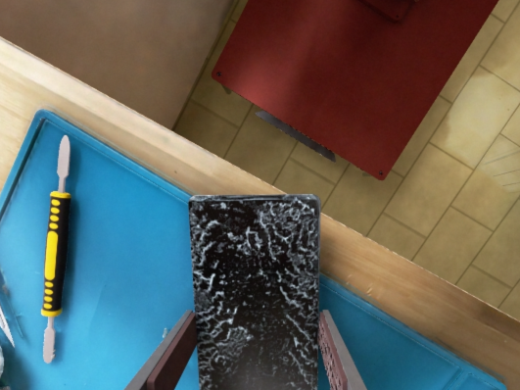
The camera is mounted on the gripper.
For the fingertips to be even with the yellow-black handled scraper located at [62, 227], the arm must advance 1.2 centimetres.
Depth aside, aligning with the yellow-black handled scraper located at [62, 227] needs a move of 12.1 centimetres left and 5.8 centimetres up.
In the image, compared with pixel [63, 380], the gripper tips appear higher.
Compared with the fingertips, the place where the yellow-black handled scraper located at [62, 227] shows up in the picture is higher.
